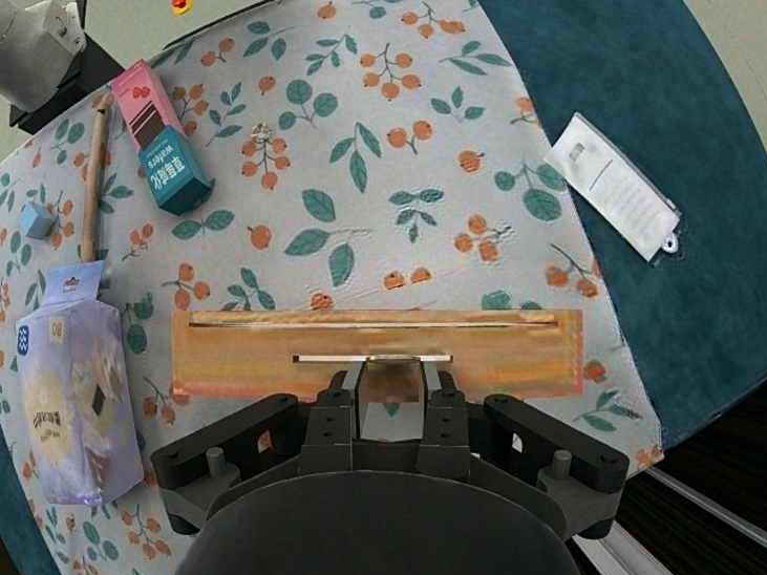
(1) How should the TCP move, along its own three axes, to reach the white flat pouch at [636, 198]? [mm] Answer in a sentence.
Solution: It's 273 mm to the right, 110 mm up and 262 mm forward.
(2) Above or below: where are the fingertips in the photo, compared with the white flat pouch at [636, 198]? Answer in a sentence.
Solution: The fingertips appear below the white flat pouch at [636, 198] in the photo.
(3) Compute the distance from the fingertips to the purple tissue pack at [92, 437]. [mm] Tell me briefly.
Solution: Around 361 mm, I'd say.
